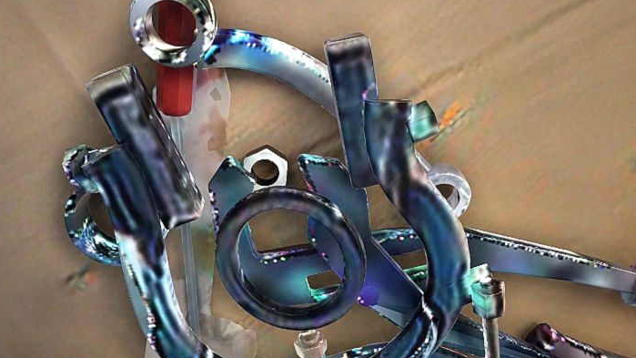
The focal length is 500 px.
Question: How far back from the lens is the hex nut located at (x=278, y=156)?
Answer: It's about 15.9 cm away.

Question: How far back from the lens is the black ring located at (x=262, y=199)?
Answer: It's about 14.4 cm away.

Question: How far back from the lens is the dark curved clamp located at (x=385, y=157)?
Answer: It's about 13.7 cm away.

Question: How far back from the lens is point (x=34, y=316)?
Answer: It's about 18.0 cm away.

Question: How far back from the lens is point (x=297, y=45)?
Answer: It's about 15.4 cm away.

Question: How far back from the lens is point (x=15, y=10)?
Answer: It's about 14.7 cm away.

